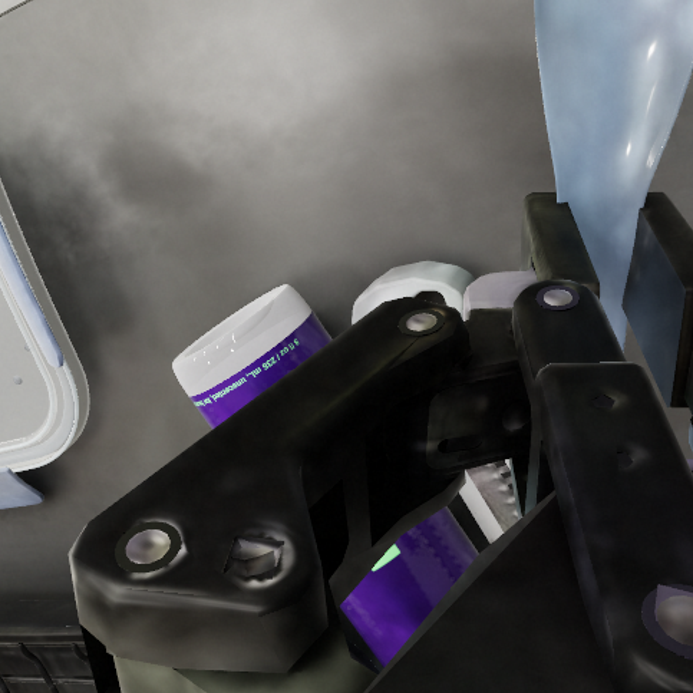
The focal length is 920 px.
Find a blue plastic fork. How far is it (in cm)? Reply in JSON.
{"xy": [621, 93], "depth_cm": 15.1}
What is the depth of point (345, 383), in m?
0.11
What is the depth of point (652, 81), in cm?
14.8
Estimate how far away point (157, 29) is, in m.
0.29
